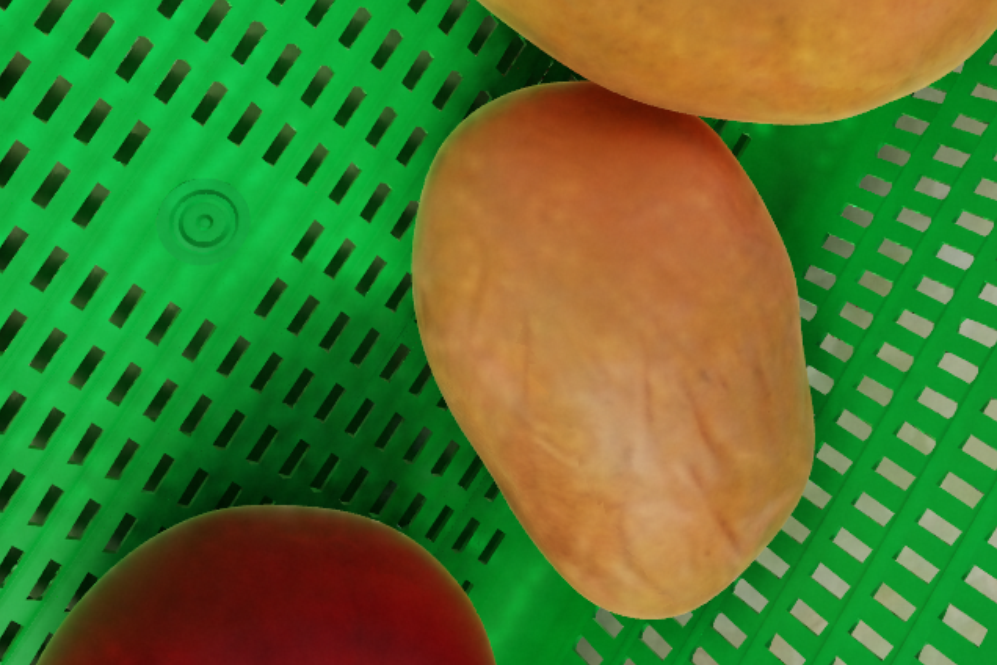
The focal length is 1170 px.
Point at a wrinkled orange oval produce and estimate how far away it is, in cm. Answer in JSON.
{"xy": [646, 272], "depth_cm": 17.5}
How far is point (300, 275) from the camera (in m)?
0.205
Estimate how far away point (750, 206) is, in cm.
18.9
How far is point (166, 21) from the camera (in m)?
0.186
